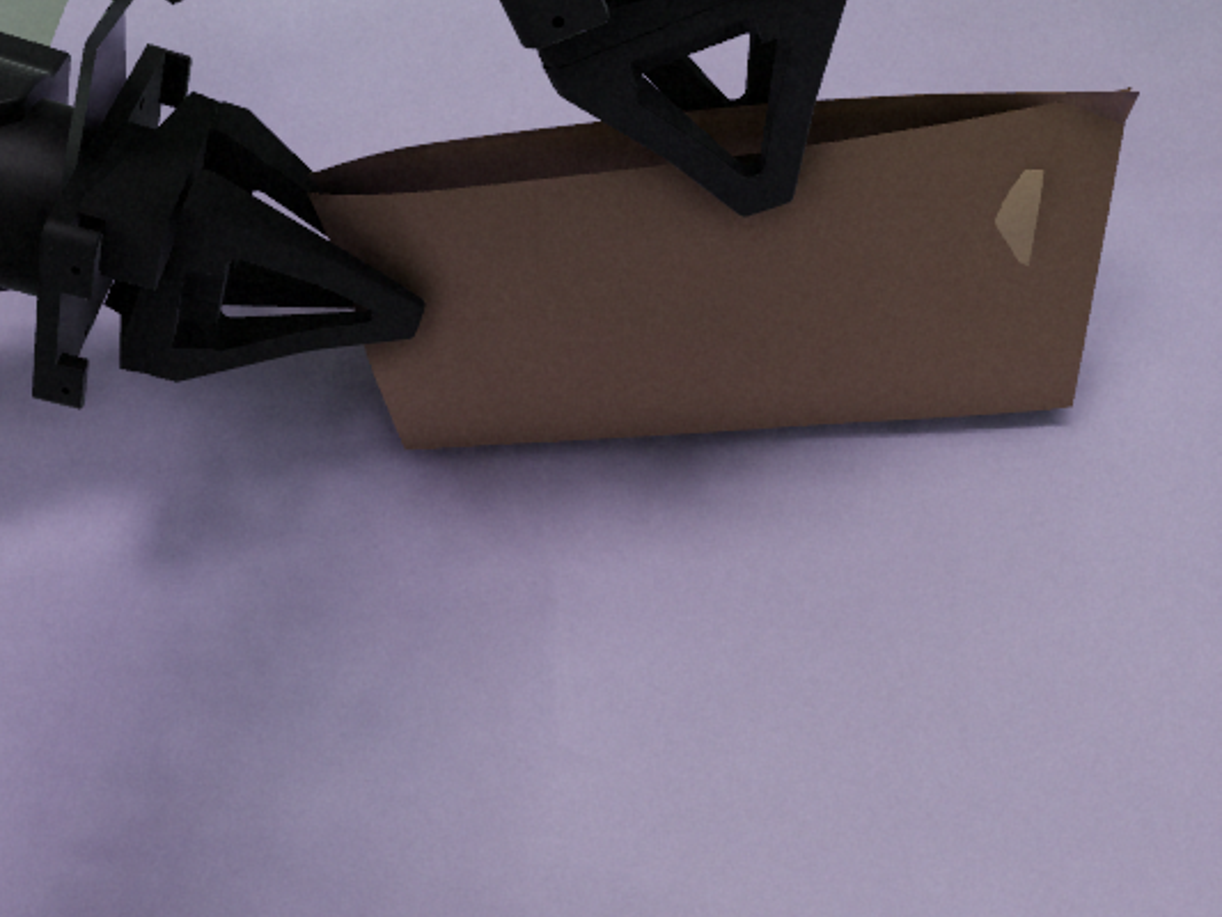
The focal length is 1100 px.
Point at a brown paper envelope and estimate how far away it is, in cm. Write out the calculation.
Position in the image: (899, 207)
Endpoints: (406, 288), (1102, 244)
Size in pixels = √((1102 - 406)² + (288 - 244)²) = 697 px
Physical size ≈ 19.6 cm
Distance = focal length · physical size / size in pixels = 1100 · 19.6 / 697 = 30.9 cm
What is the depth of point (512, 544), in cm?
36.3
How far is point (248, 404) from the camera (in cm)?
42.2
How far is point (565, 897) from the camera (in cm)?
29.5
